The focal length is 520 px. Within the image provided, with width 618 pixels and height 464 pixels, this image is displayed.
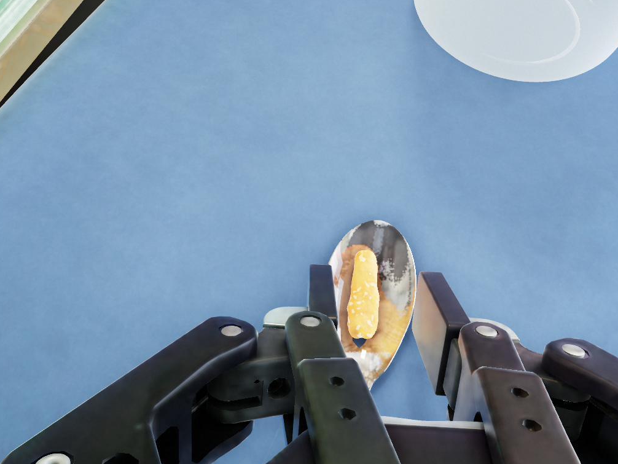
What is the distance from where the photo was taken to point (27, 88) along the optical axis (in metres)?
0.233

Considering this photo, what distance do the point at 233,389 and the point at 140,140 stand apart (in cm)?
13.9

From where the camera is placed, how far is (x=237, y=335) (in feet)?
0.378

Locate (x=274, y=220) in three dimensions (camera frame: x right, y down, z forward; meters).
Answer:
(-0.014, -0.004, 0.207)

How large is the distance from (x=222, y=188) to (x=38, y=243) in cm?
7.2

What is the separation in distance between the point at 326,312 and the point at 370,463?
61 mm

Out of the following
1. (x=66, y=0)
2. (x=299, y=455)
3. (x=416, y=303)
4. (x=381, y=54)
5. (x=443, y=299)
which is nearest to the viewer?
(x=299, y=455)

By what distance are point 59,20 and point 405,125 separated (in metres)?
0.313

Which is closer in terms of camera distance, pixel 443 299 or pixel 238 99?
pixel 443 299

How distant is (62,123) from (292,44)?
0.111 meters

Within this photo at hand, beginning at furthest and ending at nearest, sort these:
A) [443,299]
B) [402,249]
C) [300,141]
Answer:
1. [300,141]
2. [402,249]
3. [443,299]

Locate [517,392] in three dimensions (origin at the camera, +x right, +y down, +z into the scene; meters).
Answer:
(0.038, 0.030, 0.097)

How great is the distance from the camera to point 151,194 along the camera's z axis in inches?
8.23

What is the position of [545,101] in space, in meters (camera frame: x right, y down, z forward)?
(0.111, -0.061, 0.246)

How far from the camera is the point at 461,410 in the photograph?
0.378 feet

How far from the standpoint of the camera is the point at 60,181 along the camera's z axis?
0.210 metres

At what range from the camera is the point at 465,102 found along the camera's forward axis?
9.56 inches

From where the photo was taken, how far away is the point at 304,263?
0.199m

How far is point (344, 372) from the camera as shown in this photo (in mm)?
97

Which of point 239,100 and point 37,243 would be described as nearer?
point 37,243

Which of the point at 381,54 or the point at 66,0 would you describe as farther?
the point at 66,0

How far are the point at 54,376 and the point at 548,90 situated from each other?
0.242 metres

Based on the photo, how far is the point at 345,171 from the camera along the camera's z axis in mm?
220
